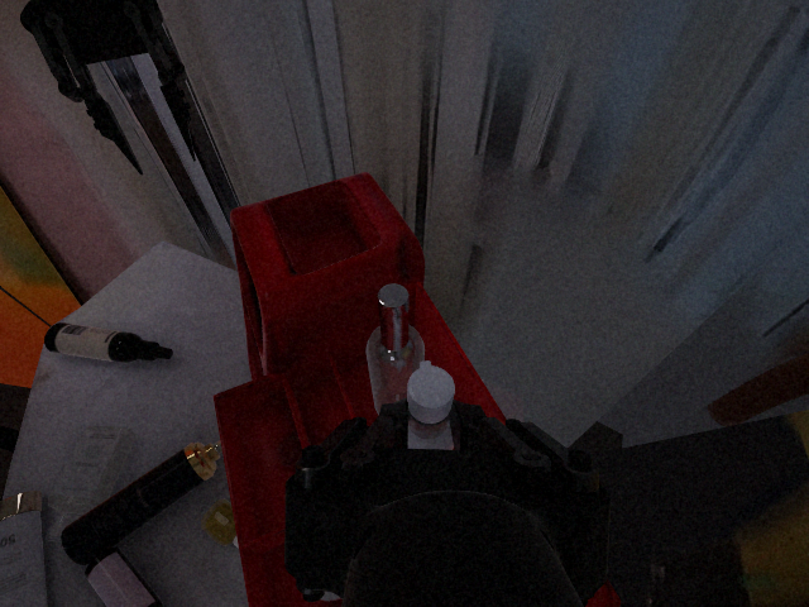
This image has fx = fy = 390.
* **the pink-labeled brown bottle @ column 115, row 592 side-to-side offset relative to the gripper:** left by 0.271 m
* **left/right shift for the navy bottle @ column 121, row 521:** left by 0.286 m
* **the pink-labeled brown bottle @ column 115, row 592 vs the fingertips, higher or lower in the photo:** lower
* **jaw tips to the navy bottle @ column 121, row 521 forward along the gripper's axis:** 0.132 m
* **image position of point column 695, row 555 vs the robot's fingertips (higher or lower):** lower
